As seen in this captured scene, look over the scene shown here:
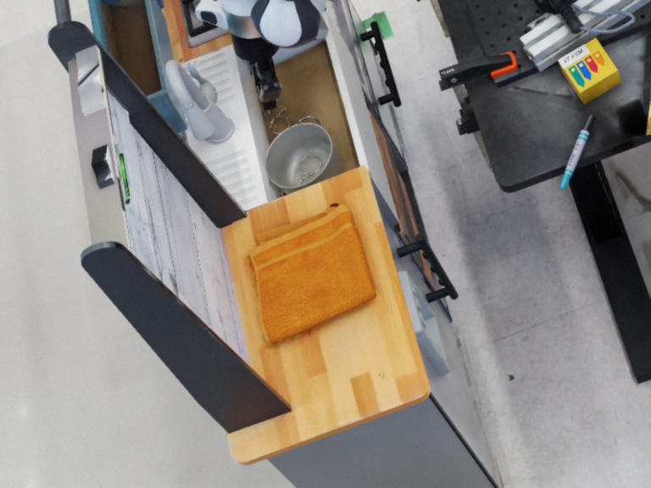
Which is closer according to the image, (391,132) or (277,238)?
(277,238)

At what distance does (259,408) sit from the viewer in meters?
2.207

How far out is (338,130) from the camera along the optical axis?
8.392ft

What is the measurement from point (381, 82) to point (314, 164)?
1.917 feet

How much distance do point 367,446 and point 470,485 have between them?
0.896 ft

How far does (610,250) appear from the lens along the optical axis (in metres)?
2.792

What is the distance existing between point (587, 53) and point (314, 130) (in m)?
0.541

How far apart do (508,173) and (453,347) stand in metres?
0.671

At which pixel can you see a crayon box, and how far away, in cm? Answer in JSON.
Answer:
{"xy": [599, 70], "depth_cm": 211.7}

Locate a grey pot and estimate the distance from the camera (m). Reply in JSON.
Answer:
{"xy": [290, 143], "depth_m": 2.547}

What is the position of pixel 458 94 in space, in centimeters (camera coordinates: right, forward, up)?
(18.5, 222.3, 20.9)

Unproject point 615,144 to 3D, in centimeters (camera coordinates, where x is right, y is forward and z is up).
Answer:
(38.1, 208.9, 13.1)

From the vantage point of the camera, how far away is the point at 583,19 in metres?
2.136

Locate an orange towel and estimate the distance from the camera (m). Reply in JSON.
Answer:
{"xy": [295, 290], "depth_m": 2.295}

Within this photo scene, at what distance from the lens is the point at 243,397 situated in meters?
2.171

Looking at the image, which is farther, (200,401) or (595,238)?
(595,238)

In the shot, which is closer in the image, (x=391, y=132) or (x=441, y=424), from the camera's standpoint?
(x=441, y=424)

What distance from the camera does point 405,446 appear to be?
2395 mm

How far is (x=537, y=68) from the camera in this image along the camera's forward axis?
2.165 m

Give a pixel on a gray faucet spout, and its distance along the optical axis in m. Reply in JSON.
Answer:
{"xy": [191, 102], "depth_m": 2.316}

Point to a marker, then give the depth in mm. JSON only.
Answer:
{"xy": [569, 170], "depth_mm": 2081}

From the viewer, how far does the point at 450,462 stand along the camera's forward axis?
247.2 cm
